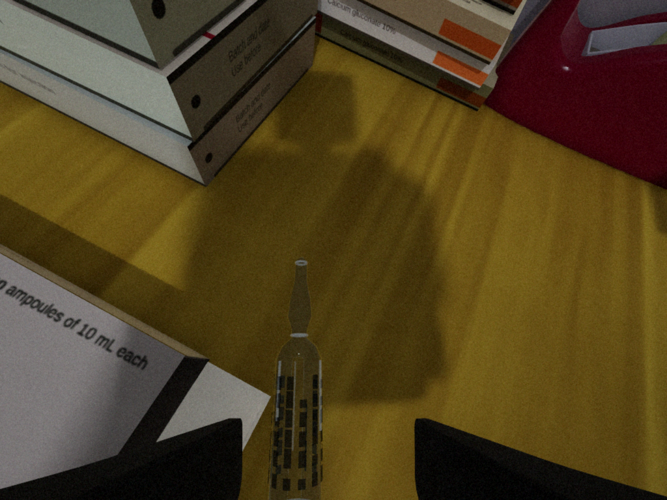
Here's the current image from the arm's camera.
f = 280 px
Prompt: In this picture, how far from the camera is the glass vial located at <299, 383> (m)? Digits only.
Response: 0.09

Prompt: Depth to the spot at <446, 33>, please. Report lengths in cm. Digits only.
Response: 14

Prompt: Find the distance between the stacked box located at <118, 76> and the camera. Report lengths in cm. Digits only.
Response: 10

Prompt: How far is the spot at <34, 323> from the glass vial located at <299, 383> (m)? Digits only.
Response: 0.08

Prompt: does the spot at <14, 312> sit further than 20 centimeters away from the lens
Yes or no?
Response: No.

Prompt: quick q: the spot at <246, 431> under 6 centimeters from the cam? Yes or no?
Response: No.

